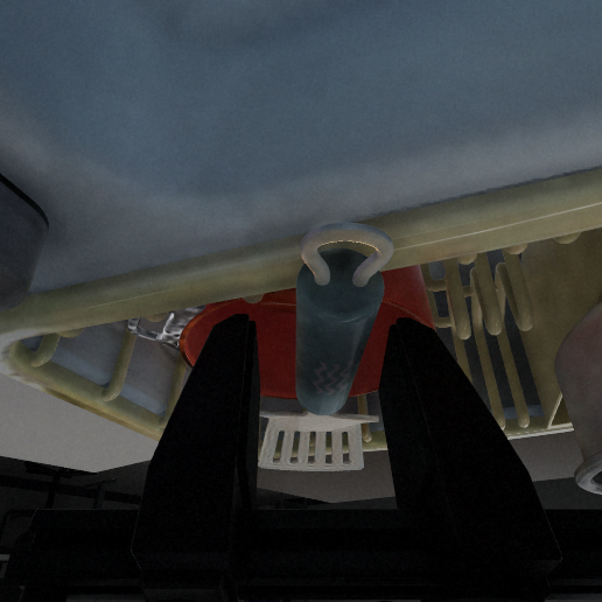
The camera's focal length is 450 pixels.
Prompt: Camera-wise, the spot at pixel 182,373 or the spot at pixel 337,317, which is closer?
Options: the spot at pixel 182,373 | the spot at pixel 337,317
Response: the spot at pixel 337,317

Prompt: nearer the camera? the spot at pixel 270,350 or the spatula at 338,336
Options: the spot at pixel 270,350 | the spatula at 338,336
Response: the spatula at 338,336

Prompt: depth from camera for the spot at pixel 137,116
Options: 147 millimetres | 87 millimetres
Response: 87 millimetres

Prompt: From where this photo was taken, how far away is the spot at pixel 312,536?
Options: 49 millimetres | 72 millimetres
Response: 72 millimetres

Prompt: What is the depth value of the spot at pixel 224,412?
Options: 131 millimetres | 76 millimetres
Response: 76 millimetres

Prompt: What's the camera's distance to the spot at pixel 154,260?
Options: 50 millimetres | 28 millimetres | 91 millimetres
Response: 91 millimetres

